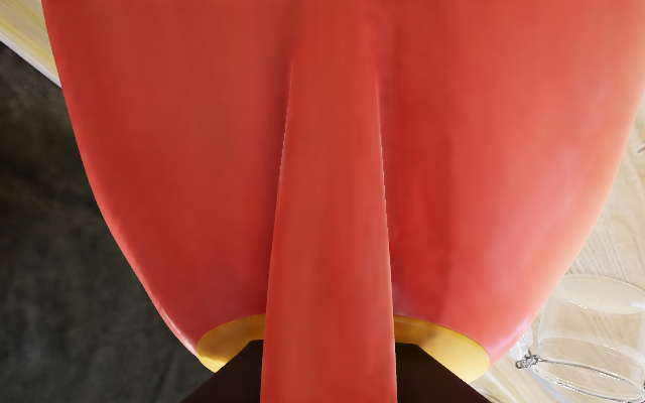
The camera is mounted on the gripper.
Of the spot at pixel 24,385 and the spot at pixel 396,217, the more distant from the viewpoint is the spot at pixel 24,385.
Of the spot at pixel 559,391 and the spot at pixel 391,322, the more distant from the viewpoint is the spot at pixel 559,391.
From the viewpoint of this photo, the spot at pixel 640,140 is 25.3 cm away.
